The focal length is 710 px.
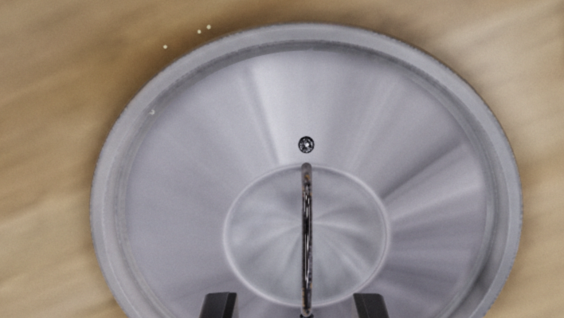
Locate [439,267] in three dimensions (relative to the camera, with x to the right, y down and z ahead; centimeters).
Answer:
(4.6, 3.2, 20.7)

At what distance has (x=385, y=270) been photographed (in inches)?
7.94

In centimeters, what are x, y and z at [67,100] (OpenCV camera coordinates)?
(-5.7, -1.5, 19.1)

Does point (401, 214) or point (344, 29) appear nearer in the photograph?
point (344, 29)

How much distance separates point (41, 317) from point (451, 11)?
153mm

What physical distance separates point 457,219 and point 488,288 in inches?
0.93

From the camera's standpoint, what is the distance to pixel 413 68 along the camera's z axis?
0.18 meters

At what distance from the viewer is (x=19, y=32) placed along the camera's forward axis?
18.3cm

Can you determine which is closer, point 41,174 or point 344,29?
point 344,29

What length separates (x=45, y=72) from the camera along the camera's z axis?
0.616 ft

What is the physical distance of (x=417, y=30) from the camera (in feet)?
0.59

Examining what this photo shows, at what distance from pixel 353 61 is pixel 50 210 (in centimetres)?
9.6

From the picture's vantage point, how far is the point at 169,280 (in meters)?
0.21

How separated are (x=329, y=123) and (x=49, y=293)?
103 millimetres

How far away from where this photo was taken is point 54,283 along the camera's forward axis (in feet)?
0.71

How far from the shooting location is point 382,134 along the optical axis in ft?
0.61

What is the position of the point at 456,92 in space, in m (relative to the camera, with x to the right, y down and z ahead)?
(0.044, -0.017, 0.179)

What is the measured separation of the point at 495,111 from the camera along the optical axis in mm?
190

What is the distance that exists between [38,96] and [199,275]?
0.07m

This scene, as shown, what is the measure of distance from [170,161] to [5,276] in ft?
0.22
